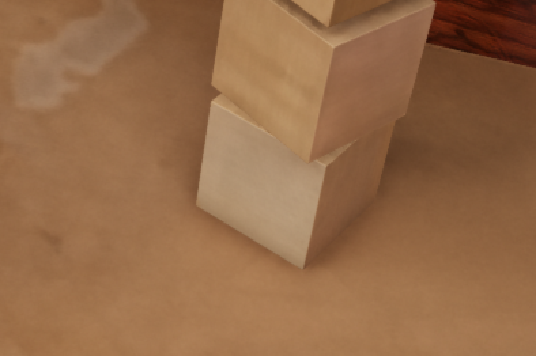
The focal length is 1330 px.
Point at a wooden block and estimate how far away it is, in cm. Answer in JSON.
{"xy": [305, 203], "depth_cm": 54.9}
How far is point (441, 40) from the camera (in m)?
0.74
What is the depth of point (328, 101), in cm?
51.4
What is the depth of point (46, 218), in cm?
57.0
